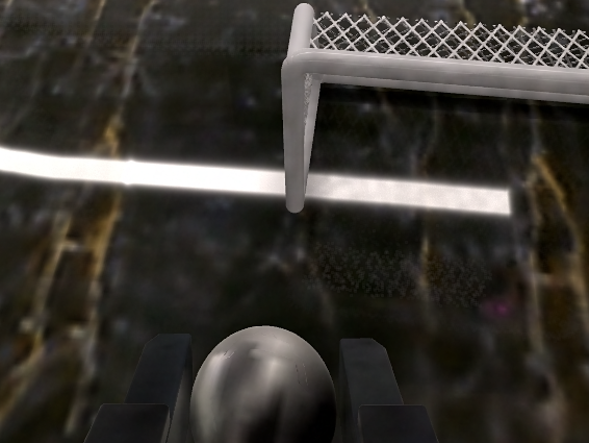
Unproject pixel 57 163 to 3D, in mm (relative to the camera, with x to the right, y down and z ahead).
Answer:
(-81, -20, 221)

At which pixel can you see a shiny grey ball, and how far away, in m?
[249, 391], 0.115 m

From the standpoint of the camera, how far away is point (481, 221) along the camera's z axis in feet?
0.681

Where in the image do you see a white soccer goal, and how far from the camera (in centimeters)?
(564,85), 14.6 centimeters

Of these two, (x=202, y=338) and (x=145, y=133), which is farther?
(x=145, y=133)

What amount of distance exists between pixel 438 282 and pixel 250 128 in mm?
84

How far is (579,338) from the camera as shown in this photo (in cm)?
18.7

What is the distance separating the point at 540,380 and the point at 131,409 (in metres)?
0.123

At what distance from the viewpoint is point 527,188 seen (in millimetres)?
214

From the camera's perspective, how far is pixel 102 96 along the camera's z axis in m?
0.237

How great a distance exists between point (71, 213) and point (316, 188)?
3.18 inches

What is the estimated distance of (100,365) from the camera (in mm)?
183

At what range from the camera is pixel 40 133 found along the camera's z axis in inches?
8.97

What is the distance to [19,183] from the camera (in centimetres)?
21.7

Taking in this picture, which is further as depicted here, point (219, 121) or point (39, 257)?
point (219, 121)

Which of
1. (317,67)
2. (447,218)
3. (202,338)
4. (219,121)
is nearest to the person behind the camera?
(317,67)

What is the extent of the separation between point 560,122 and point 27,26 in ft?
0.672

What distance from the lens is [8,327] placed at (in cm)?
19.0

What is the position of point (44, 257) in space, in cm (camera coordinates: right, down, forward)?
(-7.8, 1.1, 20.2)
